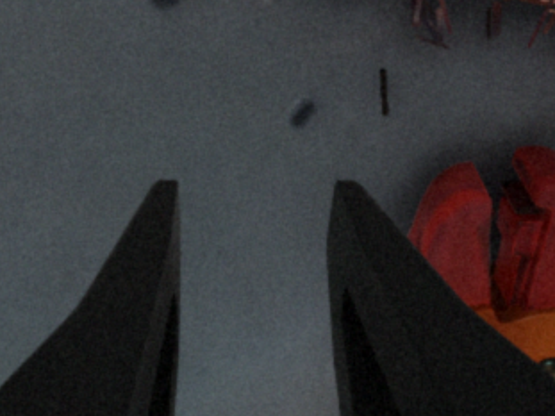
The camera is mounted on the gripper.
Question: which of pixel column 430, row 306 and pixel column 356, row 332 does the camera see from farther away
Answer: pixel column 356, row 332

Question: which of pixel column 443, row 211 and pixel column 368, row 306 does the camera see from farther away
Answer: pixel column 443, row 211

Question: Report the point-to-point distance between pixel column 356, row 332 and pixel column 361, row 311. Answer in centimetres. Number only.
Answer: 1.2

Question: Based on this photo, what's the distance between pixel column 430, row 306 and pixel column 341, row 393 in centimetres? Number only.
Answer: 3.2

